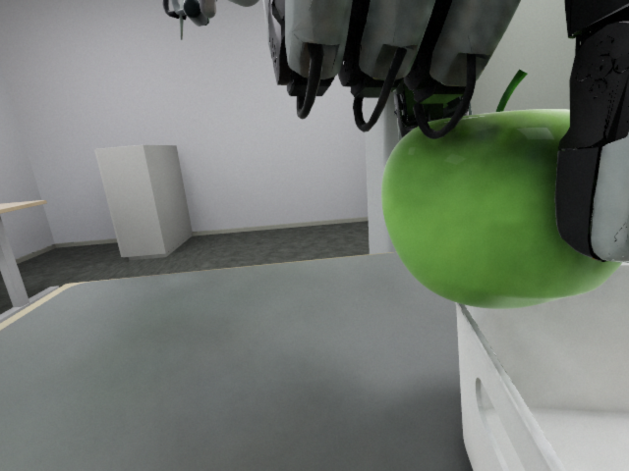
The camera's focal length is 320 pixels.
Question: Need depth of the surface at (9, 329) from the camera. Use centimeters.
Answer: roughly 36cm

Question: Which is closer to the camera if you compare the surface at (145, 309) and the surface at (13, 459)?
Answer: the surface at (13, 459)

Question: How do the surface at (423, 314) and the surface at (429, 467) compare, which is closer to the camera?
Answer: the surface at (429, 467)

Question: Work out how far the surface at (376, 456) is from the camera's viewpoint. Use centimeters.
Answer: roughly 18cm

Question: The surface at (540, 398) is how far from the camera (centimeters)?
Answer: roughly 20cm

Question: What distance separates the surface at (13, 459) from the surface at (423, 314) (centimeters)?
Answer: roughly 33cm

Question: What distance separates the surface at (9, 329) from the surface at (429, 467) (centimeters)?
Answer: roughly 45cm

